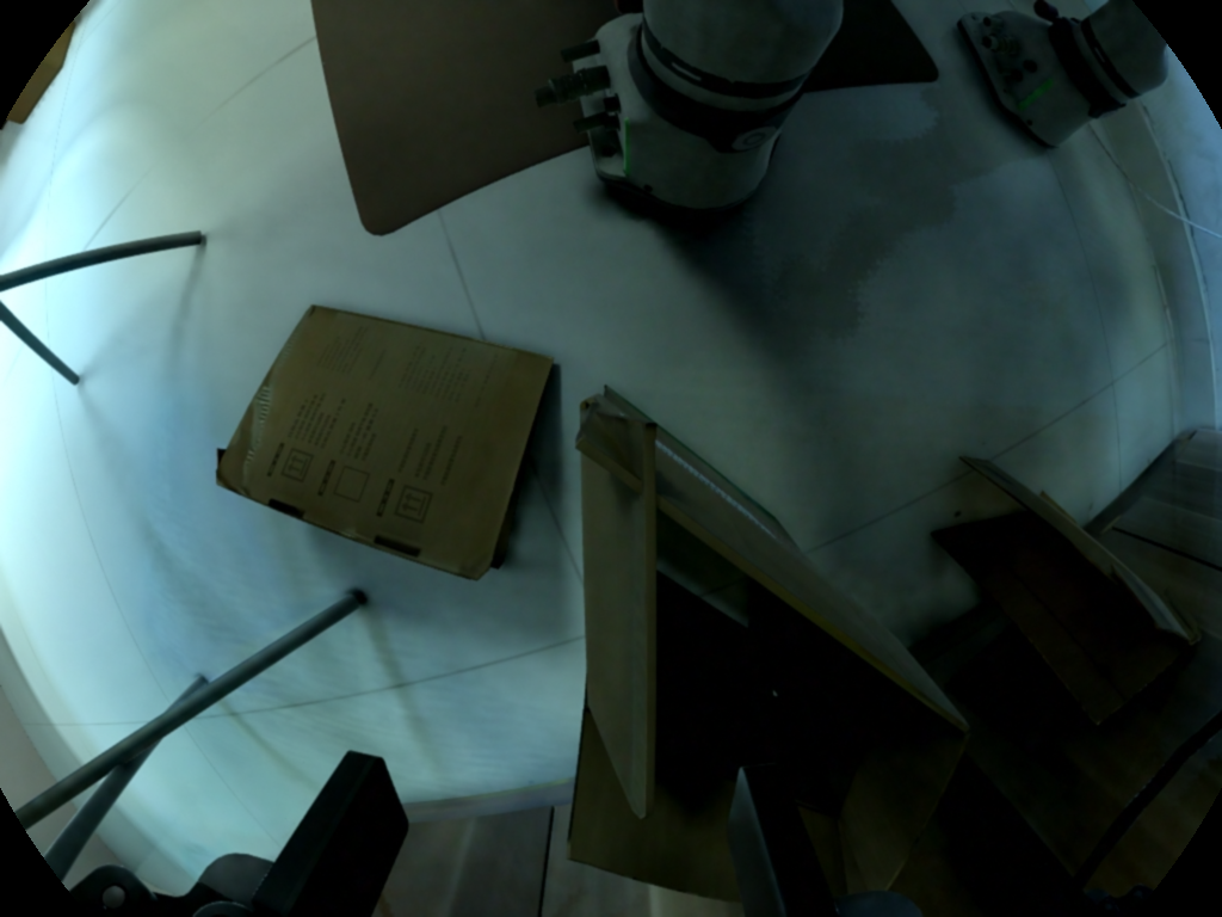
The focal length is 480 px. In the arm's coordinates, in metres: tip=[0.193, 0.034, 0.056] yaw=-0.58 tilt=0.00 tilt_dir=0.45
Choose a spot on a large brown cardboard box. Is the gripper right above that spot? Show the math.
Large brown cardboard box: at (883, 714)
Going straight down, the gripper lands at: (588, 563)
Gap right in the picture ≈ 0.165 m
Gap up in the picture ≈ -0.106 m
Picture right, in the arm's axes = (cos(yaw), sin(yaw)) = (cos(-0.58), sin(-0.58)) = (0.836, -0.548)
Picture up, in the arm's axes = (-sin(yaw), cos(yaw)) = (0.548, 0.836)
Move = gap right * picture right + gap up * picture up = 0.165 * (0.836, -0.548) + (-0.106) * (0.548, 0.836) = (0.080, -0.179) m
Target = tip + move = (0.193, 0.034) + (0.080, -0.179) = (0.273, -0.145) m
Length of the move = sqrt(0.080^2 + (-0.179)^2) = 0.196 m
Lined up (within 0.02 m)? 0.196 >= 0.02, so no
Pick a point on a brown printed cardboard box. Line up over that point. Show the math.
Brown printed cardboard box: at (357, 454)
Going straight down, the gripper lands at: (588, 563)
Gap right in the picture ≈ -0.199 m
Gap up in the picture ≈ 0.023 m
Picture right, in the arm's axes = (cos(yaw), sin(yaw)) = (cos(-0.58), sin(-0.58)) = (0.836, -0.548)
Picture up, in the arm's axes = (-sin(yaw), cos(yaw)) = (0.548, 0.836)
Move = gap right * picture right + gap up * picture up = -0.199 * (0.836, -0.548) + 0.023 * (0.548, 0.836) = (-0.154, 0.128) m
Target = tip + move = (0.193, 0.034) + (-0.154, 0.128) = (0.039, 0.162) m
Length of the move = sqrt((-0.154)^2 + 0.128^2) = 0.200 m
Lined up before the move (within 0.02 m)? 0.200 >= 0.02, so no
